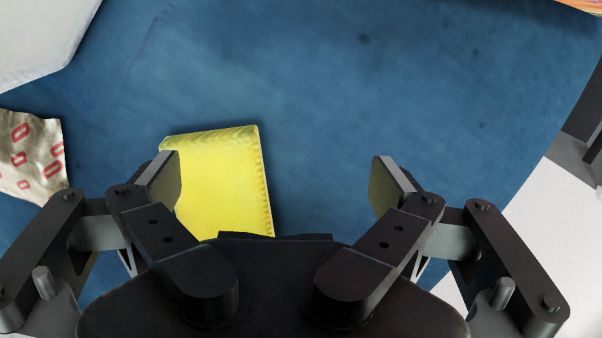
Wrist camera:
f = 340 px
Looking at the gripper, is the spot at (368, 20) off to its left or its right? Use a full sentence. The spot at (368, 20) is positioned to the gripper's right.
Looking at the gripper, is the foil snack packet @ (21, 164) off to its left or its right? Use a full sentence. The foil snack packet @ (21, 164) is positioned to the gripper's left.
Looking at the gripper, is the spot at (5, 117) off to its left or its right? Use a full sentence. The spot at (5, 117) is positioned to the gripper's left.
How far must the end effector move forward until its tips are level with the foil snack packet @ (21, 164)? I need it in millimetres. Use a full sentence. The foil snack packet @ (21, 164) lies ahead of the gripper tips, along the gripper axis, by 75 millimeters.
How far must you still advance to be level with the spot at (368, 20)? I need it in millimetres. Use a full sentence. Along the gripper's pointing direction, the spot at (368, 20) lies ahead of the fingertips by 92 millimeters.
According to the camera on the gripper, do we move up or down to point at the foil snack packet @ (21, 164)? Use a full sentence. In the gripper's camera frame, the direction toward the foil snack packet @ (21, 164) is down.
